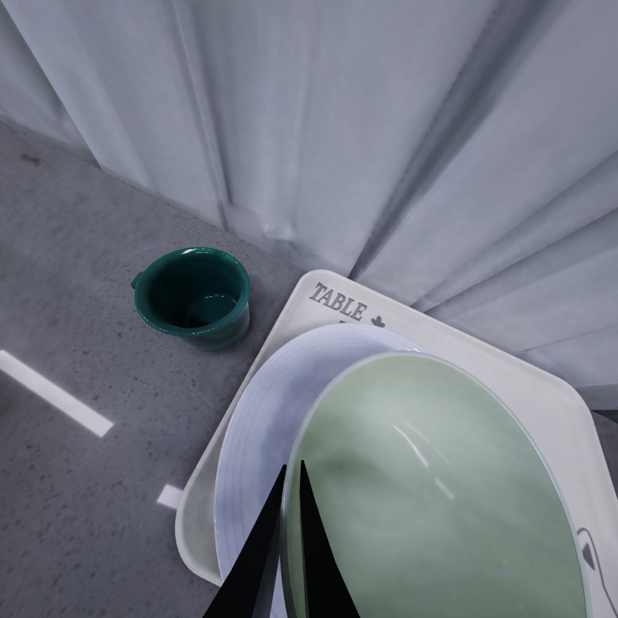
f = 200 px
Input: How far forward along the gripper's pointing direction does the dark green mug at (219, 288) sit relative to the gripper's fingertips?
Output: Roughly 14.2 cm
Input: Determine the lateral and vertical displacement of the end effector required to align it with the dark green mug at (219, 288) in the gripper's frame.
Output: Left by 9.0 cm and up by 6.3 cm
